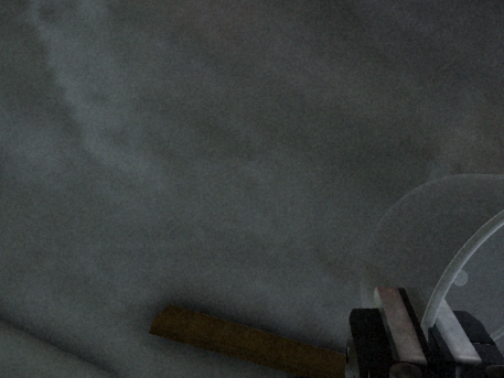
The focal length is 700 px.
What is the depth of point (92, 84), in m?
0.261
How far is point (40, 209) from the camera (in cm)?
26.3
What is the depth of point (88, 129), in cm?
26.2
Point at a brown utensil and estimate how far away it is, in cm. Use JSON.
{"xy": [225, 332], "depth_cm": 25.8}
